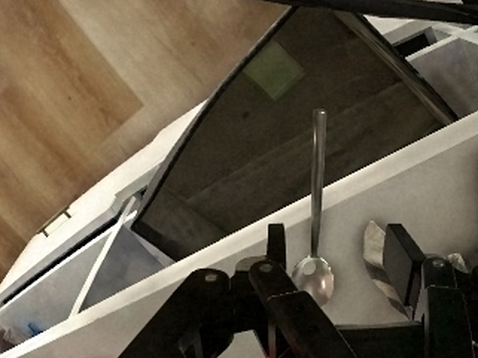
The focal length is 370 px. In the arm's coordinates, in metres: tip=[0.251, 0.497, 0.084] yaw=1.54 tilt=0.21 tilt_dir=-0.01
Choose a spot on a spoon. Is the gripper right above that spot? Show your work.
Spoon: at (322, 275)
Going straight down, the gripper lands at: (320, 173)
Error right in the picture ≈ 0.009 m
Error up in the picture ≈ -0.091 m
Picture right, in the arm's axes = (cos(yaw), sin(yaw)) = (cos(1.54), sin(1.54)) = (0.031, 1.000)
Picture up, in the arm's axes = (-sin(yaw), cos(yaw)) = (-1.000, 0.031)
Move = error right × picture right + error up × picture up = 0.009 × (0.031, 1.000) + (-0.091) × (-1.000, 0.031) = (0.091, 0.006) m
Goal = tip + move = (0.251, 0.497) + (0.091, 0.006) = (0.342, 0.503) m
Length of the move = √(0.091² + 0.006²) = 0.091 m
Lined up (within 0.02 m)? 0.091 ≥ 0.02, so no
